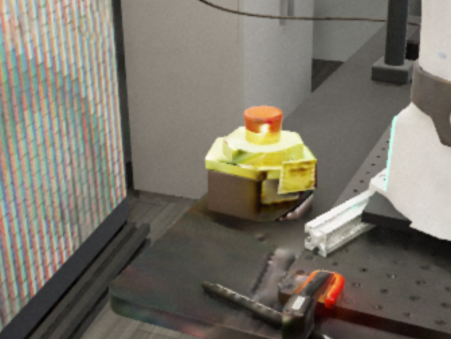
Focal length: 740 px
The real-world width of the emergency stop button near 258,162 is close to 116 millimeters.
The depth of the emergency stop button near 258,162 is 751 millimeters.
